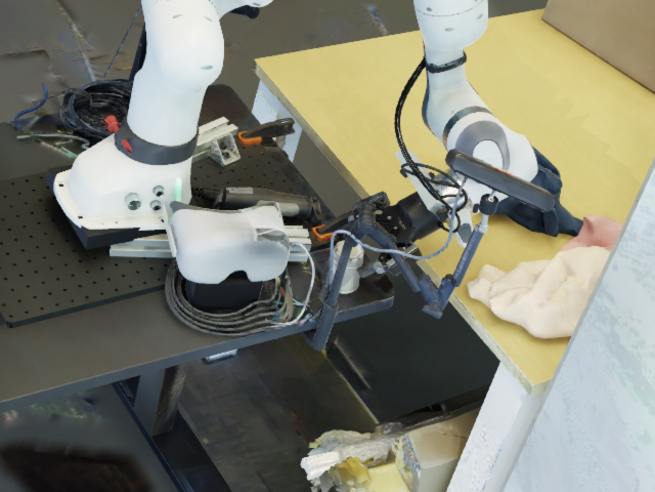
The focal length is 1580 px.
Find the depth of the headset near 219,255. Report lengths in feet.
7.9
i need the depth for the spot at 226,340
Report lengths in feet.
8.1
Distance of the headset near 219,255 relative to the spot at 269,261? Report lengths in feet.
0.3
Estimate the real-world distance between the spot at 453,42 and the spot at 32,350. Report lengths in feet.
2.6
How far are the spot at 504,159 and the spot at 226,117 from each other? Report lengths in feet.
2.0
